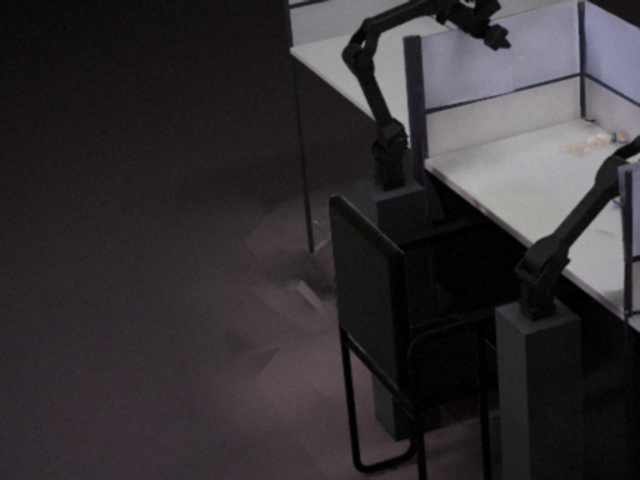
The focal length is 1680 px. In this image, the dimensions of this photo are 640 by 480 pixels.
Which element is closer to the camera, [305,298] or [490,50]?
[490,50]

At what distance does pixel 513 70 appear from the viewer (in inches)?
179.74

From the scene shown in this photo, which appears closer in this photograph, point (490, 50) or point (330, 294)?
point (490, 50)

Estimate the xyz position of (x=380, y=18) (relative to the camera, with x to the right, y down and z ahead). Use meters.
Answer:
(0.152, -0.556, 4.216)

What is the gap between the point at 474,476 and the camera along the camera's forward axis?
4.510 metres

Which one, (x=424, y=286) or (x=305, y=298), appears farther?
(x=305, y=298)

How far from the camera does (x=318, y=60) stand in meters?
5.298

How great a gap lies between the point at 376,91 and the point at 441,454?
1.040 metres

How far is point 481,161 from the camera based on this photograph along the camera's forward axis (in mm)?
4515

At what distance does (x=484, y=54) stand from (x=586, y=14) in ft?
1.013

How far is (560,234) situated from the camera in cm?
370.6

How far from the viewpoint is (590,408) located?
4756 mm

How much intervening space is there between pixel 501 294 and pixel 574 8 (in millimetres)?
856

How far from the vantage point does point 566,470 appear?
3.890m

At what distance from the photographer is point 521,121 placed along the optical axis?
15.215ft

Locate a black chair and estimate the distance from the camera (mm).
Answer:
(359, 256), 4001 mm

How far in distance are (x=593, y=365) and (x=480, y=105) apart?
0.911 m

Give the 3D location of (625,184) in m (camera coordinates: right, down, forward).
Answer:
(0.649, -0.118, 3.572)
